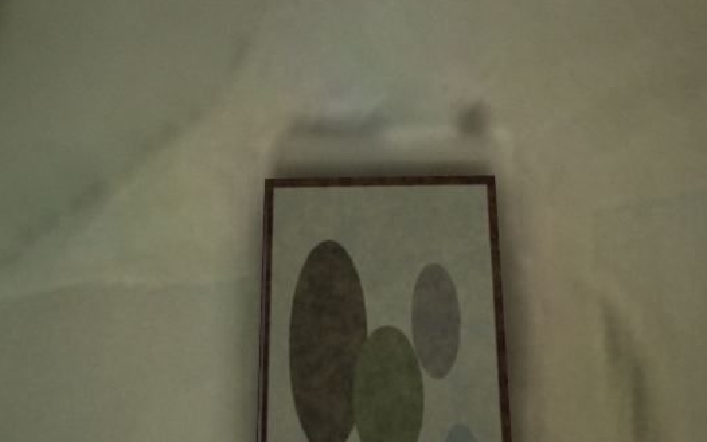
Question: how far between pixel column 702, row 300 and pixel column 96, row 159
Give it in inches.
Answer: 4.9 in

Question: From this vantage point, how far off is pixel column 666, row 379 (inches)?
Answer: 8.4 in

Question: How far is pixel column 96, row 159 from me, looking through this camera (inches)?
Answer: 9.2 in

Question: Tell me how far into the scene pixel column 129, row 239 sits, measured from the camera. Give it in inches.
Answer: 8.9 in

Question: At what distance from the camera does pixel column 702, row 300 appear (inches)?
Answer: 8.6 in

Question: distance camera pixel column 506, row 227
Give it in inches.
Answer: 8.9 in

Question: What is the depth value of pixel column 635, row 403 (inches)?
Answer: 8.3 in

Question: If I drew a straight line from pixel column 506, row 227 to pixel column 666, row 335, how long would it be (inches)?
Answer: 1.4 in

